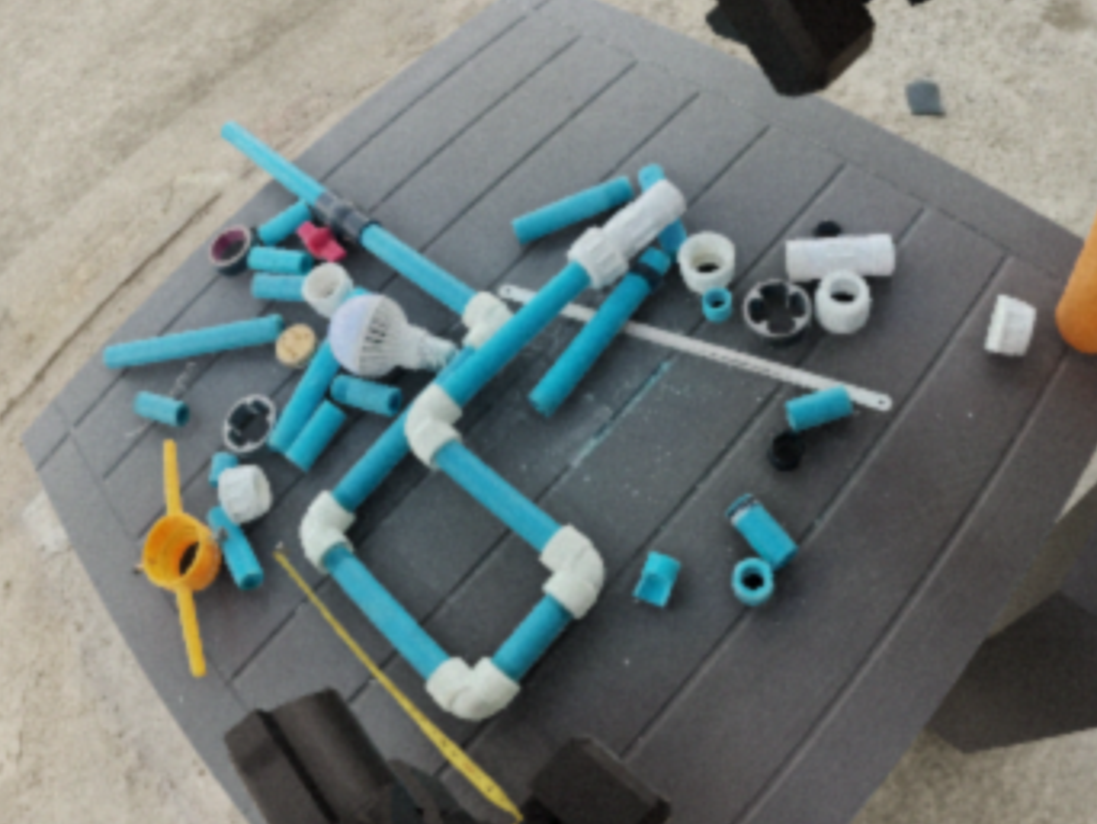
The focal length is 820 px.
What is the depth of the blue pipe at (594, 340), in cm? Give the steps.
Physical size ≈ 15.1 cm
Endpoints: (539, 410), (663, 253)
Size in the image = √((663 - 539)² + (410 - 253)²) = 200 px
Distance = focal length × physical size / size in the image = 820 × 15.1 / 200 = 61.9 cm
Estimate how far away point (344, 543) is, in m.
0.53
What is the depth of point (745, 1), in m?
0.27
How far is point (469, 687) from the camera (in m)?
0.46
